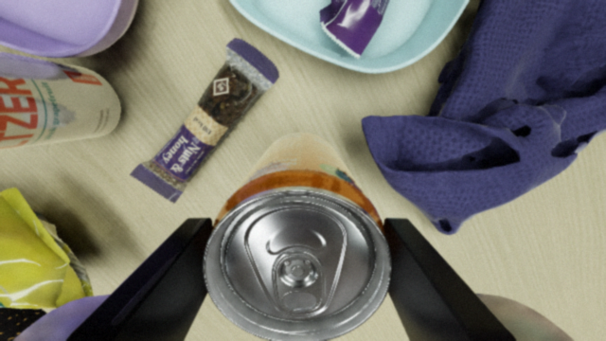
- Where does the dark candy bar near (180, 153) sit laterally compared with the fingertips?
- left 10.4 centimetres
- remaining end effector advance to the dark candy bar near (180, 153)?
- 11.4 centimetres
